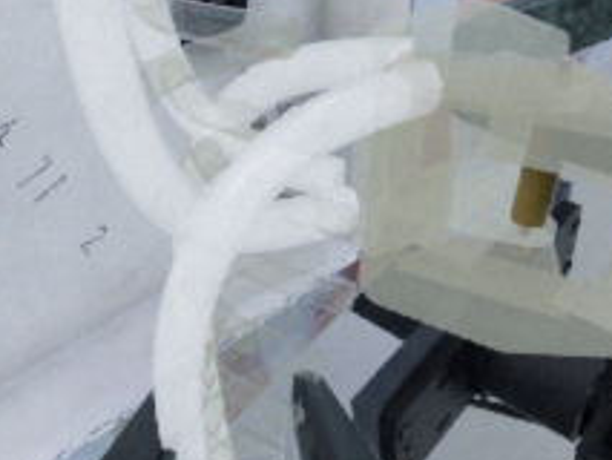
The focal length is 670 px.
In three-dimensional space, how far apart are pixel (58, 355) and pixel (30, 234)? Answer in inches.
approximately 1.6 in
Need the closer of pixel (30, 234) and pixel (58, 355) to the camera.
pixel (30, 234)
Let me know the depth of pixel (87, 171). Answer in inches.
approximately 6.2 in
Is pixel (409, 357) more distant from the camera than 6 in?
yes
